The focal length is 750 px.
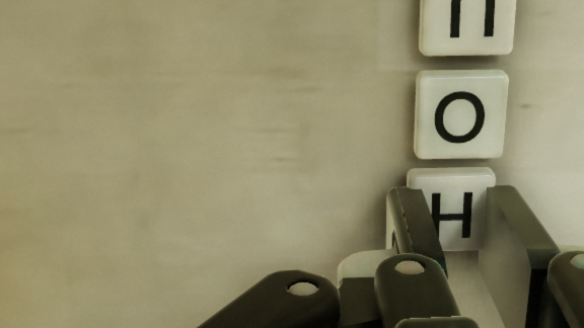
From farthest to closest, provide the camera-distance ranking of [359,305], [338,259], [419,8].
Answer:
[338,259]
[419,8]
[359,305]

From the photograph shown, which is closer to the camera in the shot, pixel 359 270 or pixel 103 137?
pixel 359 270

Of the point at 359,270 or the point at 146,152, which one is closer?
the point at 359,270

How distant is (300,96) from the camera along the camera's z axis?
16.3cm

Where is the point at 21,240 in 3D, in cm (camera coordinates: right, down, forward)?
(-6.4, 1.8, 17.6)

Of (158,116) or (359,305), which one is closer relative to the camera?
(359,305)

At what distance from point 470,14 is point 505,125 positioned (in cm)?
2.8

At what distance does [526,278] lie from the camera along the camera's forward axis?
134 millimetres

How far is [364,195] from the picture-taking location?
171mm

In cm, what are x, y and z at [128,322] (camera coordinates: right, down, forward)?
(-4.0, 3.9, 18.3)

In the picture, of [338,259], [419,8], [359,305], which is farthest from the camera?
[338,259]

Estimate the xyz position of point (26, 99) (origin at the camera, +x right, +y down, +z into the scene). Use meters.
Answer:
(-0.058, -0.014, 0.165)

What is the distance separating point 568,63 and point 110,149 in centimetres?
10.2

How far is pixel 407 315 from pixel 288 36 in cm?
7.2

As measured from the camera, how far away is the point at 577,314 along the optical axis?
0.364 feet

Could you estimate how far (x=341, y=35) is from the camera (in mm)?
159

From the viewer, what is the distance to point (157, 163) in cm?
16.9

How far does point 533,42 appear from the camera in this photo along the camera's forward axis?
6.24 inches

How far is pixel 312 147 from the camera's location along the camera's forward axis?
0.549 ft

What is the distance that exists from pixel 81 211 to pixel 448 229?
8.4cm

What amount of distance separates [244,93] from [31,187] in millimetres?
54

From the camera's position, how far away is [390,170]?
0.169 meters
